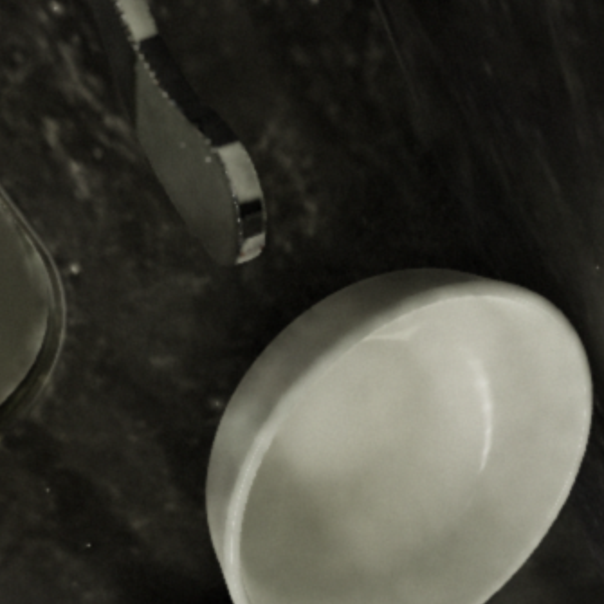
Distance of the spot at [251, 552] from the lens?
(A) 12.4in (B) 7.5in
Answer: A
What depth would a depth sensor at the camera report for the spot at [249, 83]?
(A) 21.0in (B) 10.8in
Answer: B
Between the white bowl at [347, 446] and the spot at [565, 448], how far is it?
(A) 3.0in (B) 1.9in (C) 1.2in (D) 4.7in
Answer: A
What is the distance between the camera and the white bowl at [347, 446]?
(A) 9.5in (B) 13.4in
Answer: B
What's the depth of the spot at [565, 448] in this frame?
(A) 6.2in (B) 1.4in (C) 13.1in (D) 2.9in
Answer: C
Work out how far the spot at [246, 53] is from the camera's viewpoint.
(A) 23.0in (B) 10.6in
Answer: B
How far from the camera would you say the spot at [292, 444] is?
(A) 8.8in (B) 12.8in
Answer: B
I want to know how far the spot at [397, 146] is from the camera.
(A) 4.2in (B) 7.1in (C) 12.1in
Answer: C
